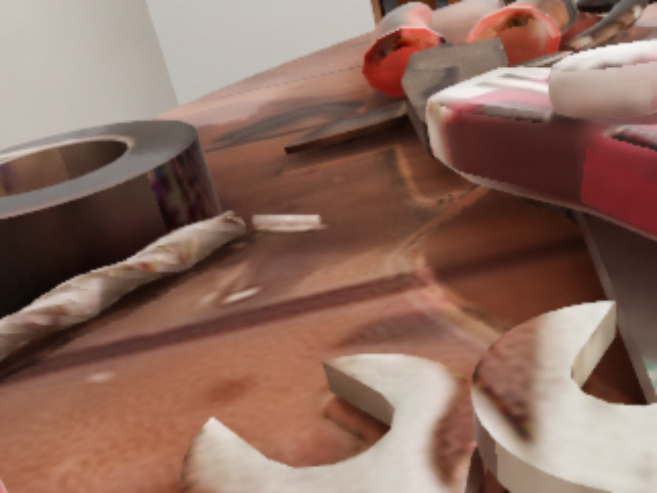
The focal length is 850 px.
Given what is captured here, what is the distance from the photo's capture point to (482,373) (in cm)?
8.7

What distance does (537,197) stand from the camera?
132mm

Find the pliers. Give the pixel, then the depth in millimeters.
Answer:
[537,19], 252 millimeters

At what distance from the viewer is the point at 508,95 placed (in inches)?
5.79

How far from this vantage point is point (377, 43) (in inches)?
10.47

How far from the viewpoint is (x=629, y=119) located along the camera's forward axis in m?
0.115

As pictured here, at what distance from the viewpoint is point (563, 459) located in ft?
0.236

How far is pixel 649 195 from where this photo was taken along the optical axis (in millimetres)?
102
